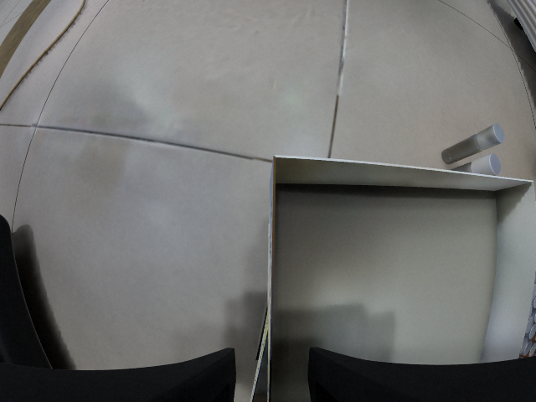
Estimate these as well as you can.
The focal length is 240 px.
<question>Advance the TCP 10 cm along its approach direction: would it remain short of the capped vial at (487, 136)? Write 1 for yes and 0 for no.</question>
<answer>0</answer>
<question>Is the capped vial at (487, 136) left or right of the robot hand?</question>
<answer>right</answer>
<question>How far do I need to slide sideways to line up with the spot at pixel (378, 356), in centimetres?</question>
<answer>right 5.5 cm</answer>
<question>How far ahead of your fingertips is the spot at pixel (89, 249), counting only the way the gripper faces, in centimetres?</question>
<answer>12.8 cm</answer>
